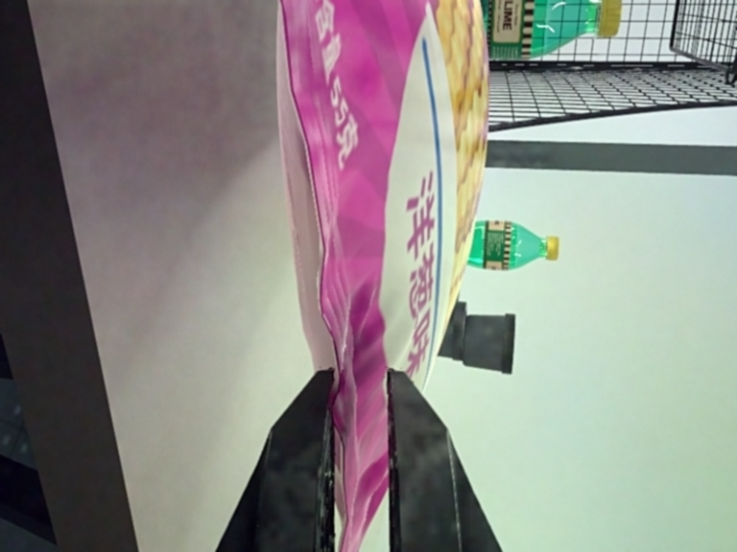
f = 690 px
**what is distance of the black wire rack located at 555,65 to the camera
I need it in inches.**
21.5 inches

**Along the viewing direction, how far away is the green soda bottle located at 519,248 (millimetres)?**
814 millimetres

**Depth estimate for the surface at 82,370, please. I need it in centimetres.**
15.9 centimetres

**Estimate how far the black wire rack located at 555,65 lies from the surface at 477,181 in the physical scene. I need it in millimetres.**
435 millimetres

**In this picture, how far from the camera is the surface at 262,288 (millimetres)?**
261 millimetres

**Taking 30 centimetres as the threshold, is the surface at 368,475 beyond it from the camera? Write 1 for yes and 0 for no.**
0

